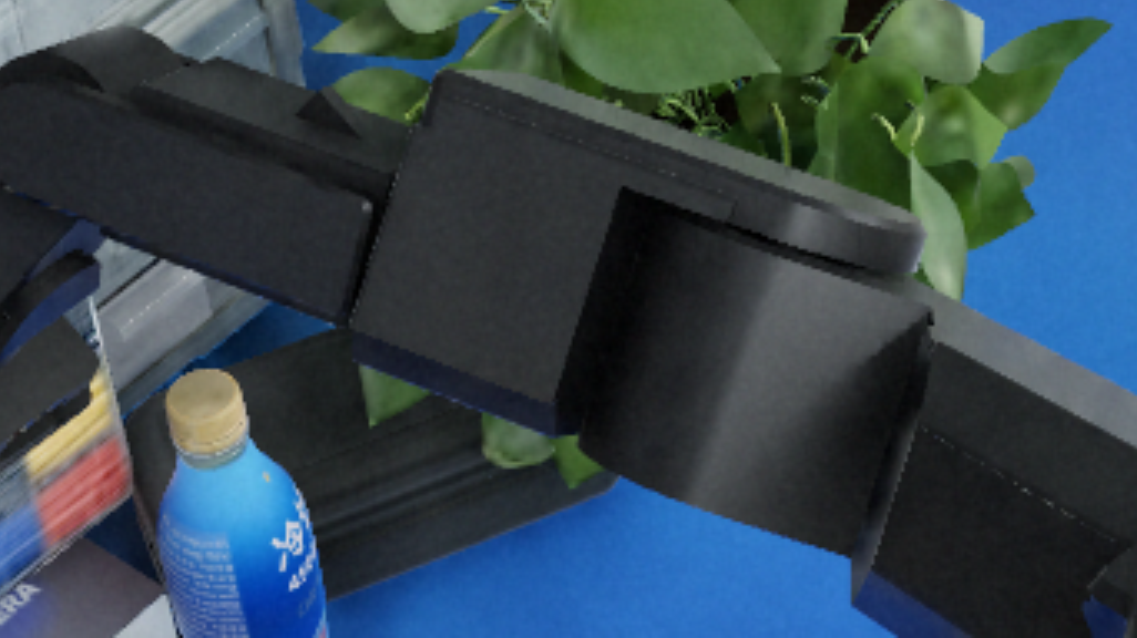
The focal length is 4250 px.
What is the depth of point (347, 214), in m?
1.410
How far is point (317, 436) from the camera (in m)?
1.770
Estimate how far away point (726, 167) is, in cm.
137.2
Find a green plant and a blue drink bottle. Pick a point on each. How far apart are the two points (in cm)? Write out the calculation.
Green plant: pixel (689, 44), depth ≈ 168.2 cm
Blue drink bottle: pixel (237, 576), depth ≈ 161.7 cm
Gap in the image plane ≈ 26.5 cm
Depth gap = 168.2 − 161.7 = 6.5 cm
Total distance = √(gap in the image plane² + depth gap²) = √(26.5² + 6.5²) = 27.3 cm
